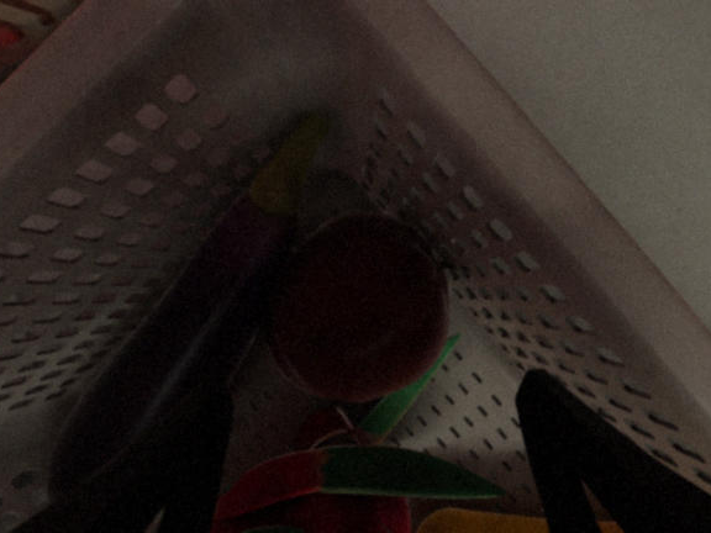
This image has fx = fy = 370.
the depth at the dark red round fruit at (345, 341)?
Answer:
Somewhere near 11.6cm.
Who's closer to the camera, the spot at (689, 470) or the spot at (220, 157)?
Answer:
Pretty sure it's the spot at (689, 470).
Figure out whether the spot at (547, 31) or the spot at (258, 30) is nearer the camera.
Answer:
The spot at (258, 30) is the nearer one.
